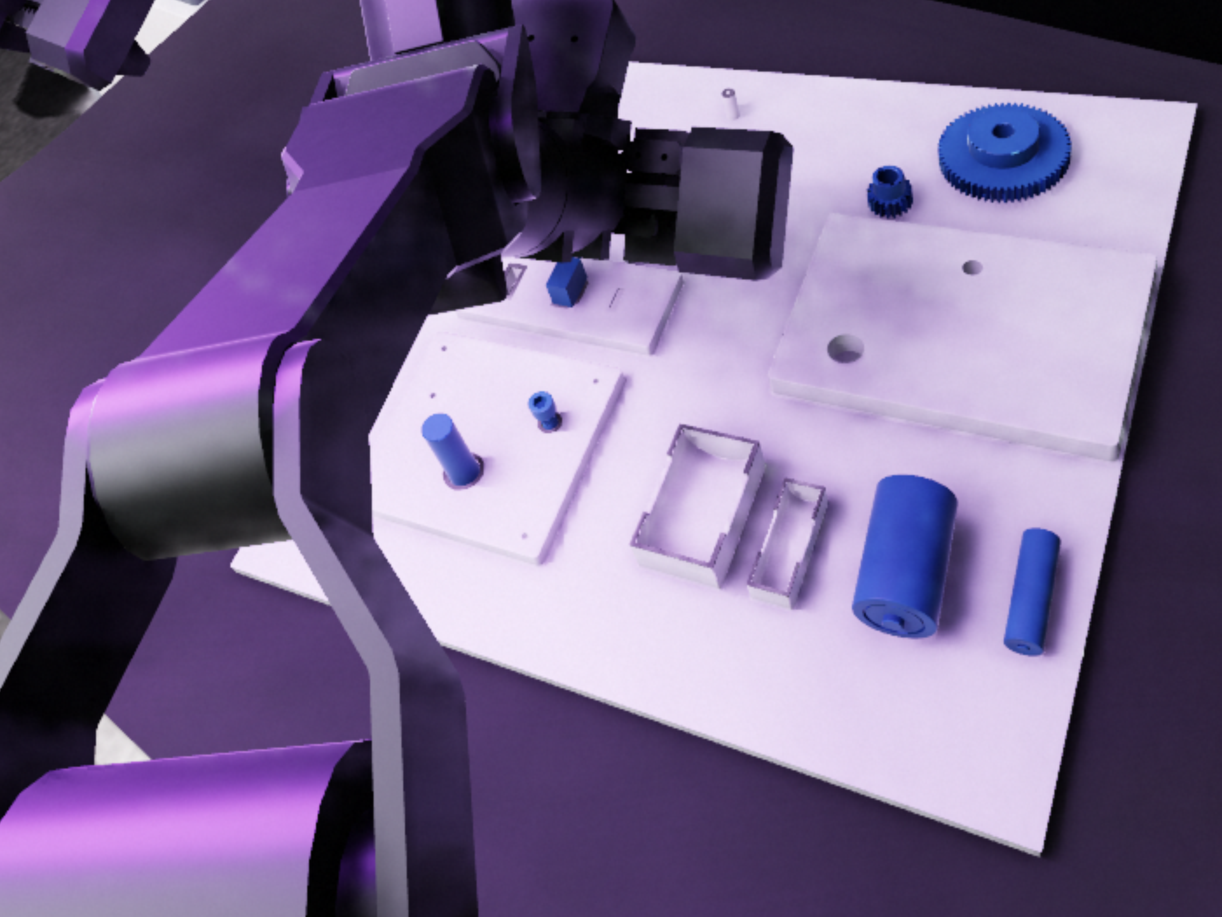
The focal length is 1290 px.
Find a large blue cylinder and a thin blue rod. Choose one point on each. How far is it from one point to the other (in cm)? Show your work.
Large blue cylinder: pixel (885, 577), depth ≈ 51.0 cm
Thin blue rod: pixel (1032, 627), depth ≈ 49.7 cm
Gap in the image plane ≈ 5.5 cm
Depth gap = 51.0 − 49.7 = 1.3 cm
Distance = √(gap in the image plane² + depth gap²) = √(5.5² + 1.3²) = 5.7 cm
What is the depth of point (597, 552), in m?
0.59
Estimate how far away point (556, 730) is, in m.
0.55
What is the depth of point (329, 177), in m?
0.36
